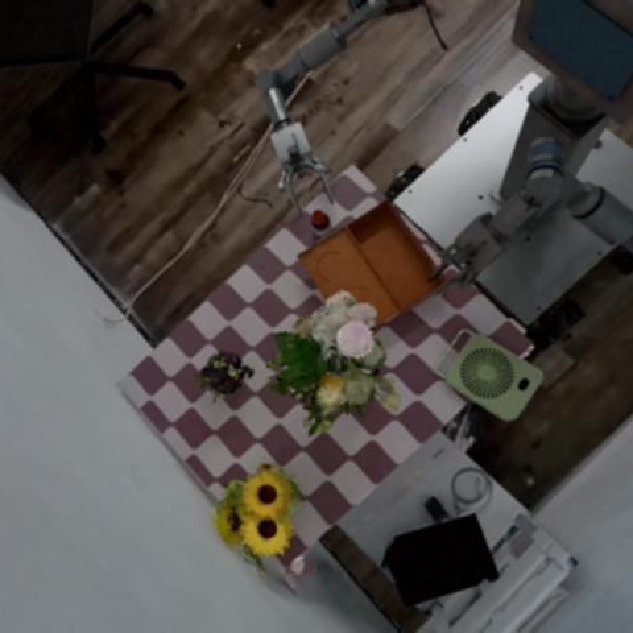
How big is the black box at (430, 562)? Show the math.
Actual size ≈ 25.4 cm
Opposite edges: (391, 574), (487, 545)
Apparent size = √((487 - 391)² + (574 - 545)²) = 100 px
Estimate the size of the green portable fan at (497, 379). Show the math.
Actual size ≈ 20.1 cm
Opposite edges: (448, 347), (528, 399)
Apparent size = √((528 - 448)² + (399 - 347)²) = 95 px
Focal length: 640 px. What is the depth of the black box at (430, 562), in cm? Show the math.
Distance from the camera = focal length × actual size / apparent size = 640 × 25.4 / 100 = 162.6 cm
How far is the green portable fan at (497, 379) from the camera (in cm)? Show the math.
Distance from the camera = focal length × actual size / apparent size = 640 × 20.1 / 95 = 135.4 cm
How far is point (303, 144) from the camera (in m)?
1.582
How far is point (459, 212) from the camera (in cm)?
197.4
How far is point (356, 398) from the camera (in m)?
1.230
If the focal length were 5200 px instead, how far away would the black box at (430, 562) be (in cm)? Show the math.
Distance from the camera = focal length × actual size / apparent size = 5200 × 25.4 / 100 = 1320.8 cm
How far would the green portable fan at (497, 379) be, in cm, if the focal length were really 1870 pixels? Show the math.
Distance from the camera = focal length × actual size / apparent size = 1870 × 20.1 / 95 = 395.7 cm
